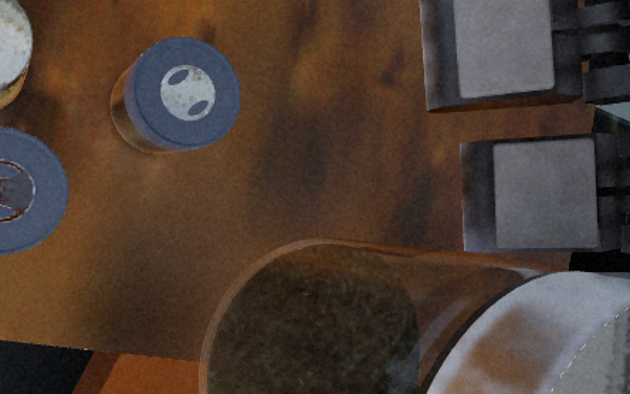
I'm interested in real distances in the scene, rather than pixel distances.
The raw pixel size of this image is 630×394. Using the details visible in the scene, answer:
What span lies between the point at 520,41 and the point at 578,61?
17mm

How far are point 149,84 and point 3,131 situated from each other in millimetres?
108

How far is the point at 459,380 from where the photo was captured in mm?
95

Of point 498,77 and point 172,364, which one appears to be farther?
point 172,364

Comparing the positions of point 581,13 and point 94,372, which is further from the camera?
point 94,372

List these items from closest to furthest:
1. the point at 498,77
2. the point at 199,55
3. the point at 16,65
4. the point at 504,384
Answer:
1. the point at 504,384
2. the point at 498,77
3. the point at 16,65
4. the point at 199,55

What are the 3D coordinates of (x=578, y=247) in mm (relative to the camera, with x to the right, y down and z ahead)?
(63, 12, 145)

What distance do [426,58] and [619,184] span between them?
58 mm

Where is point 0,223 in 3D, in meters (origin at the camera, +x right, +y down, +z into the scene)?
(-0.215, 0.018, 0.406)

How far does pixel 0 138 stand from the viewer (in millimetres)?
406

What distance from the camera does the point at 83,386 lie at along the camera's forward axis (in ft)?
3.362

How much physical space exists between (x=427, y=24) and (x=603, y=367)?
8.6 centimetres

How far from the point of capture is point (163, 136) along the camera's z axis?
1.518 feet

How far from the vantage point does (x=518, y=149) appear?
0.149 metres

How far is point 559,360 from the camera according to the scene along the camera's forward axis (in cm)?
8.6

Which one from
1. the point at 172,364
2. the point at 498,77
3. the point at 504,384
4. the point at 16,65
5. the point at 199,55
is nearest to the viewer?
the point at 504,384

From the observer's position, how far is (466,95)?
0.136 metres

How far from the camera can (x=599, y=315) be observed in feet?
0.299

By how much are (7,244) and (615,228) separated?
0.385m

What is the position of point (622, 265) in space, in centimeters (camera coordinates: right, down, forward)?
(94.5, 21.2, 187.5)

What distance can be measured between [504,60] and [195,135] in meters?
0.369

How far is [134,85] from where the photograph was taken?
0.451 m

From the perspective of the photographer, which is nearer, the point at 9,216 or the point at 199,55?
the point at 9,216
